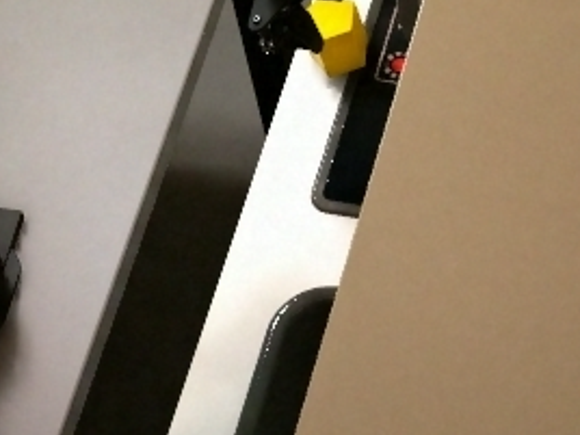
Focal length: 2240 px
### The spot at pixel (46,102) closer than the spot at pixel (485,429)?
nope

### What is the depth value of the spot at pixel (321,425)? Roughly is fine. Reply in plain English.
From the viewpoint of this photo, the spot at pixel (321,425) is 92 cm away.

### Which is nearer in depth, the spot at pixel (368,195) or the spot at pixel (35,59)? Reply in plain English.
Of the spot at pixel (368,195) and the spot at pixel (35,59), nearest the camera position is the spot at pixel (368,195).

